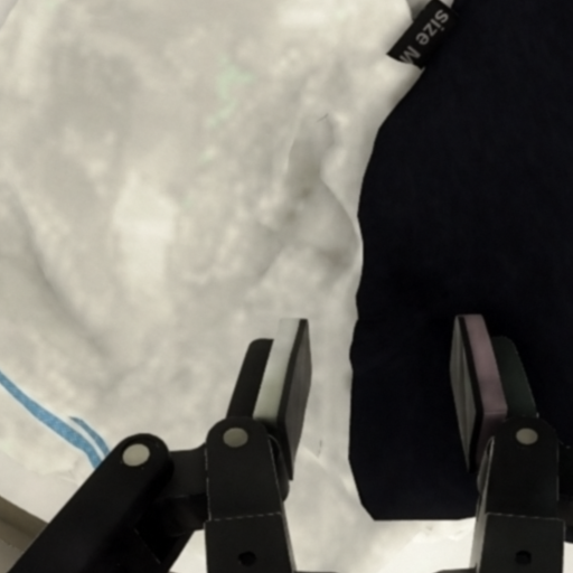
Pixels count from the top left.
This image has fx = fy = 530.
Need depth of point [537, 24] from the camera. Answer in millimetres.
Approximately 125 mm.

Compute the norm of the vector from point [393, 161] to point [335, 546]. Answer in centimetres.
Estimated: 13.3 cm.

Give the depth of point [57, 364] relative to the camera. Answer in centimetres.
19.9 cm from the camera.

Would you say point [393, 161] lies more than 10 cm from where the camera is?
yes

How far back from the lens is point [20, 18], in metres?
Maybe 0.160 m.

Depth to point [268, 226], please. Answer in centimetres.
18.7 cm, roughly.

